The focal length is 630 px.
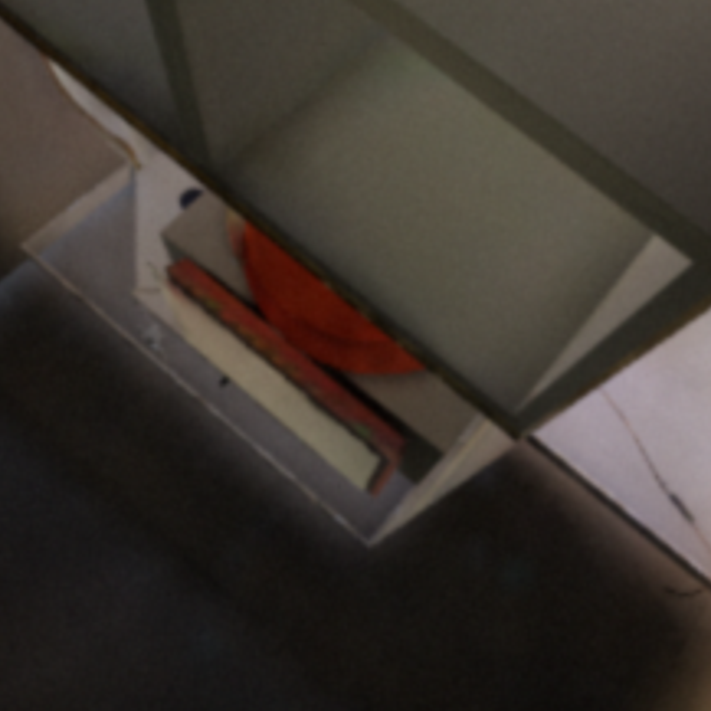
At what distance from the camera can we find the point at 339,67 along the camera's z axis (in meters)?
0.607

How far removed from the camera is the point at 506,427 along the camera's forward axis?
50.6 cm

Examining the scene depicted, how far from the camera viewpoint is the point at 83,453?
1867mm

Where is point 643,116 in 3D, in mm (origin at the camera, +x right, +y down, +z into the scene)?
(125, -101, 267)

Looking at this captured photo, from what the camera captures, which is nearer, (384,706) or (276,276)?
(276,276)

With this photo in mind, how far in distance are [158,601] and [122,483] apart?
351mm

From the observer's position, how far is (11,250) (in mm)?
1995

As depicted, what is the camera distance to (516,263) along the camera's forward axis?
550mm

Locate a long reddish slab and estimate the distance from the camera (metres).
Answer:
[224, 312], 0.910 metres

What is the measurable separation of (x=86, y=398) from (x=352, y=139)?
1.593m

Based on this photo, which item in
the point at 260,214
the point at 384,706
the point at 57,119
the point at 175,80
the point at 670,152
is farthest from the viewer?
the point at 57,119

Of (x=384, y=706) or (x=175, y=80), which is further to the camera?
(x=384, y=706)

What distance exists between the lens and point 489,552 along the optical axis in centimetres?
183.3

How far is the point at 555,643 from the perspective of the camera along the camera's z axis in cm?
174.9

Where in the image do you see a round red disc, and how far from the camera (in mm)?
(381, 362), 920 mm

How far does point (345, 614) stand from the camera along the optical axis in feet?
5.731

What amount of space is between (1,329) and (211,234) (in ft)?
4.306

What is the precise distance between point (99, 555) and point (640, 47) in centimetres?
184.4

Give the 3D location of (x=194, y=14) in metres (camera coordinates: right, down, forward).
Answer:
(-0.099, -0.214, 0.423)
